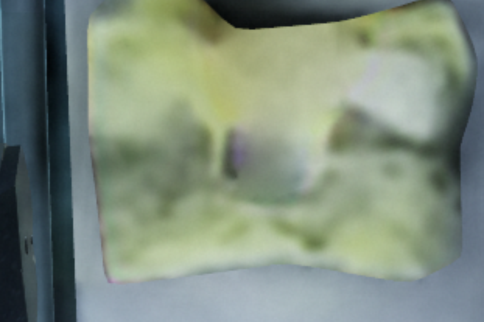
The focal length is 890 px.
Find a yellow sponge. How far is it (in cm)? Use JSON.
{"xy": [213, 154], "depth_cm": 9.9}
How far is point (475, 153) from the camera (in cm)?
11.5
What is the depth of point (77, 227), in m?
0.115
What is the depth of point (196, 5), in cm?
9.9
